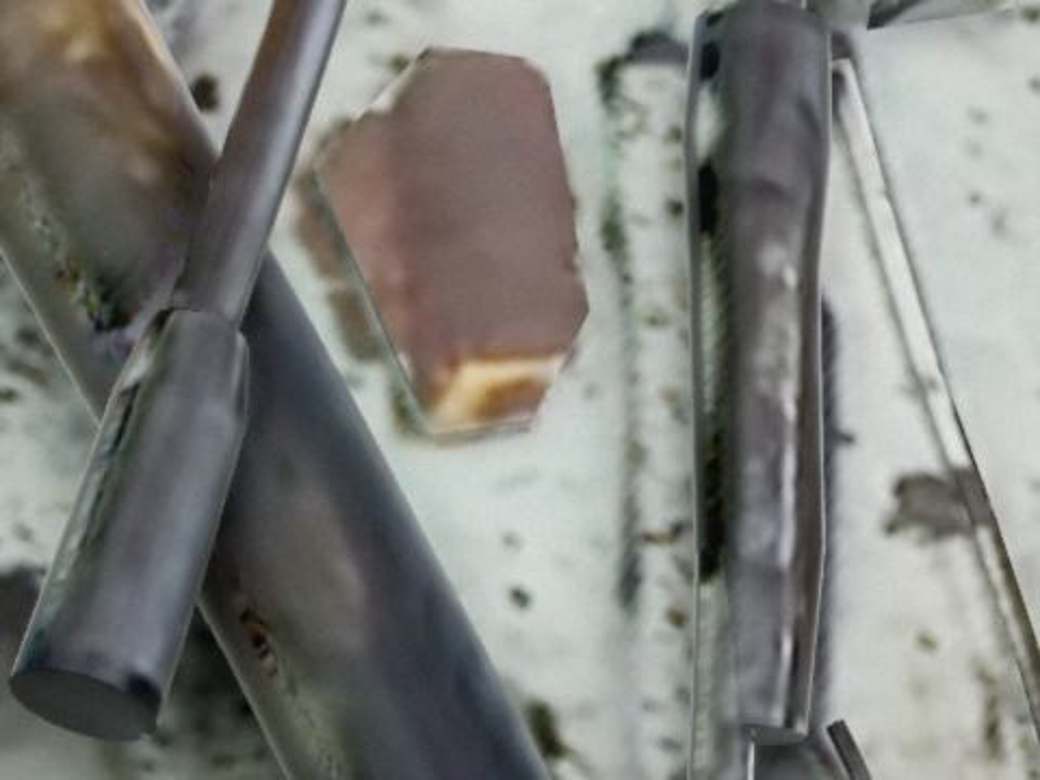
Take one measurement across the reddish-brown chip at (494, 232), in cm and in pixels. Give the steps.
True size ≈ 2.9 cm
Edges: (351, 258), (573, 218)
Apparent size = √((573 - 351)² + (258 - 218)²) = 226 px
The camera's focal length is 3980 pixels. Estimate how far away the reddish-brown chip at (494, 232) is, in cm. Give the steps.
Depth = focal length · true size / apparent size = 3980 · 2.9 / 226 = 51.1 cm
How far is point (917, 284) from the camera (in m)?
0.520
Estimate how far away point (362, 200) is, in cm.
51.6
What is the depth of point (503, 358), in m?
0.509
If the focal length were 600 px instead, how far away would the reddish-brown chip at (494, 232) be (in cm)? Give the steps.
Depth = focal length · true size / apparent size = 600 · 2.9 / 226 = 7.7 cm
